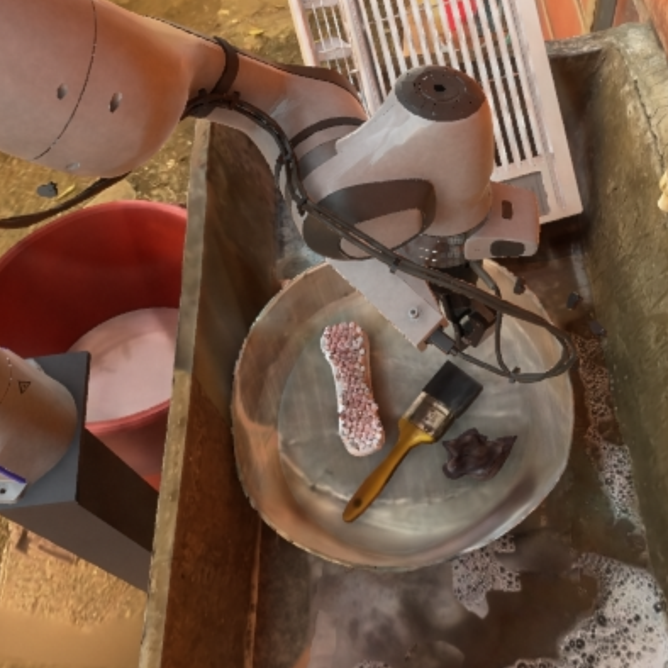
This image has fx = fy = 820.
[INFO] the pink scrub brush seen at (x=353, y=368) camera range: 39 inches
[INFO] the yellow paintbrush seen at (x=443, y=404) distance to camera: 38 inches
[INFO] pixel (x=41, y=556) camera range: 72 inches
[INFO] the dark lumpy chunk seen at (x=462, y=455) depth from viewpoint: 36 inches
